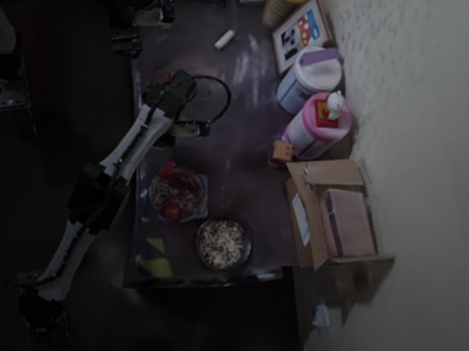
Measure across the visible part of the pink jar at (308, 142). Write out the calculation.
Actual size ≈ 12.3 cm
Edges: (289, 123), (320, 154)
Apparent size = √((320 - 289)² + (154 - 123)²) = 44 px
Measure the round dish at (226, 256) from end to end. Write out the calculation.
Actual size ≈ 14.3 cm
Edges: (203, 223), (242, 263)
Apparent size = √((242 - 203)² + (263 - 223)²) = 56 px
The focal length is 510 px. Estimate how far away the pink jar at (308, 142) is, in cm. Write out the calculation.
Distance = focal length × actual size / apparent size = 510 × 12.3 / 44 = 142.6 cm
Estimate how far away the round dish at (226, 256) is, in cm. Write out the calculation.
Distance = focal length × actual size / apparent size = 510 × 14.3 / 56 = 130.2 cm
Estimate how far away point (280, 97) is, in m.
1.49
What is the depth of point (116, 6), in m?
1.05
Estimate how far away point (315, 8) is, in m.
1.43
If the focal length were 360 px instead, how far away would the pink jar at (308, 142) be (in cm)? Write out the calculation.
Distance = focal length × actual size / apparent size = 360 × 12.3 / 44 = 100.6 cm
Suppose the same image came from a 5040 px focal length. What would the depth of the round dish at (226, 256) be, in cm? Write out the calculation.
Distance = focal length × actual size / apparent size = 5040 × 14.3 / 56 = 1287.0 cm
